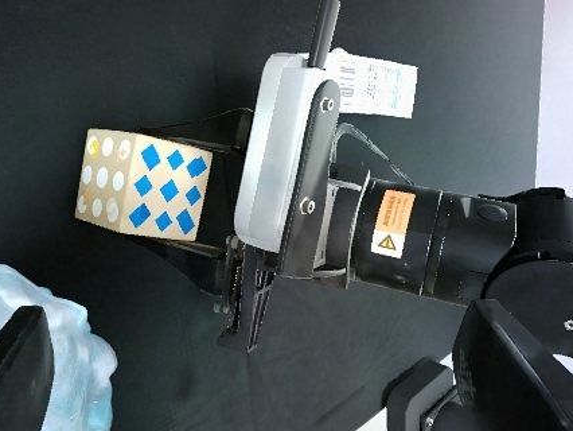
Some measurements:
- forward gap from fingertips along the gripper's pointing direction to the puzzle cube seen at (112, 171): 19.3 centimeters
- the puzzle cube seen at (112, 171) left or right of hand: left
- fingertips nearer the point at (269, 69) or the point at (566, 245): the point at (269, 69)
